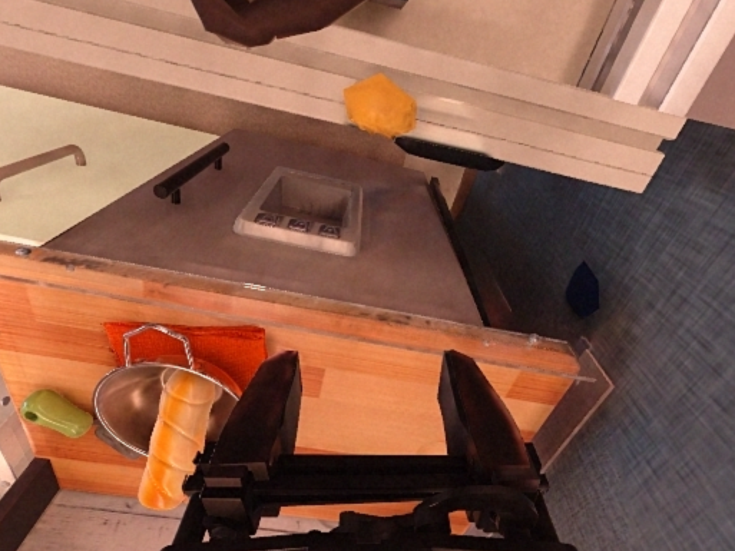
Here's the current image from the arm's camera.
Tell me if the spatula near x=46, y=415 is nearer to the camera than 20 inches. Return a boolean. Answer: true
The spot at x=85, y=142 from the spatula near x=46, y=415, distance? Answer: roughly 14.9 inches
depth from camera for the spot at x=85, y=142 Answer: roughly 19.5 inches
